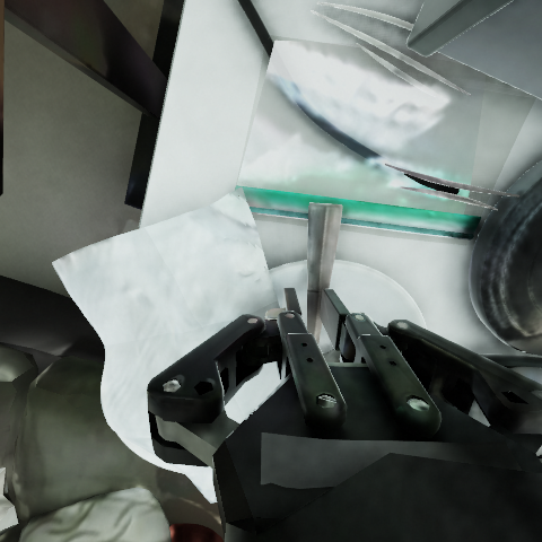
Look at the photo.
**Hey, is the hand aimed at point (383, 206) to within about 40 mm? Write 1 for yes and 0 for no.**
0

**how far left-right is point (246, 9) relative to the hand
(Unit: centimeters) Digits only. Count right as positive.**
-3.8

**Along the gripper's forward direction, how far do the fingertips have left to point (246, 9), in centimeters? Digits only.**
1.6

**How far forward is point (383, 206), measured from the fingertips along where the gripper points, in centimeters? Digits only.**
2.1

